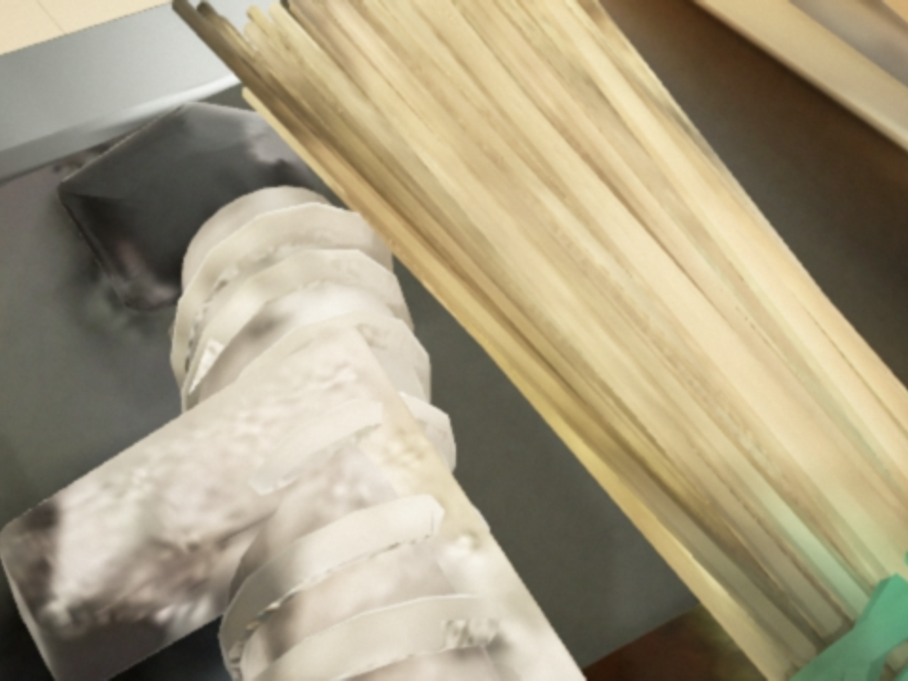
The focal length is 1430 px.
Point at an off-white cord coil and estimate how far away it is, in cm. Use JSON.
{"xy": [301, 337], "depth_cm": 17.7}
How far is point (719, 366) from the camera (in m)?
0.17
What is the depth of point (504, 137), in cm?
20.2
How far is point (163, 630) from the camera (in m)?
0.17
